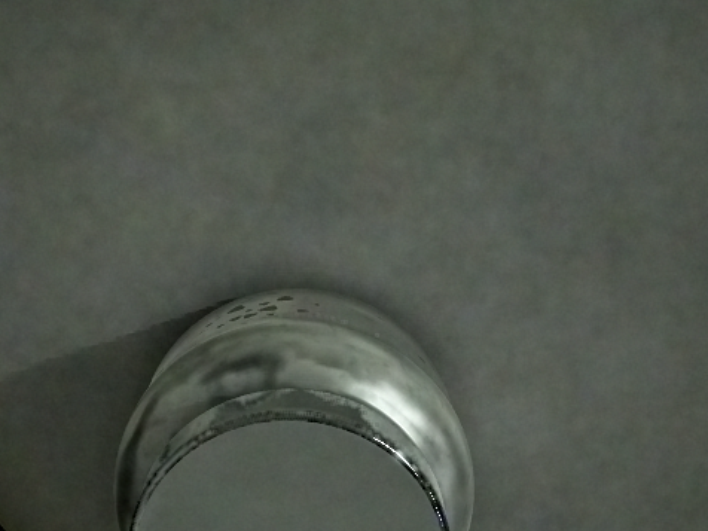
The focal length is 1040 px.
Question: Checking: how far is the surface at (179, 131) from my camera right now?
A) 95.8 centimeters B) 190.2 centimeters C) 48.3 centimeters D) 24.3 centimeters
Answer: D)

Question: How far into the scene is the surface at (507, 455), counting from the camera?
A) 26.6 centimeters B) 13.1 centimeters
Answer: A)

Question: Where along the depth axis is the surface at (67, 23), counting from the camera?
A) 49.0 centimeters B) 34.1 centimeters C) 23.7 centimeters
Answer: C)

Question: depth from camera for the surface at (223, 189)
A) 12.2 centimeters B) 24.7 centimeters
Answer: B)

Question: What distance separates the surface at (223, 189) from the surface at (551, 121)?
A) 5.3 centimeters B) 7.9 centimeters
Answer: B)

